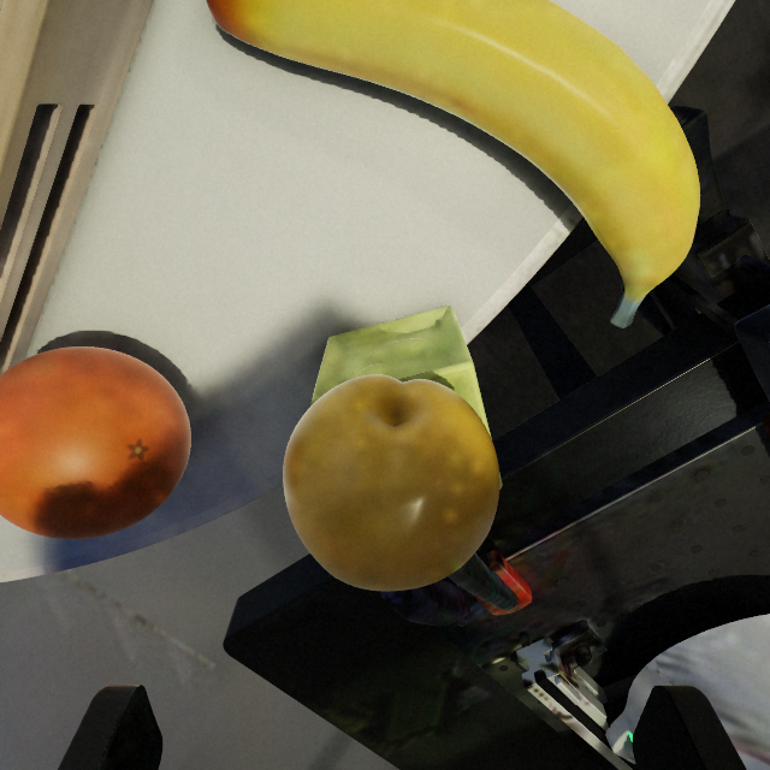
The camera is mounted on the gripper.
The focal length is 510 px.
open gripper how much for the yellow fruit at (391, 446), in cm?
5.6 centimeters.
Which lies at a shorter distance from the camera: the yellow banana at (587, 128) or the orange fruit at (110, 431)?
The yellow banana.
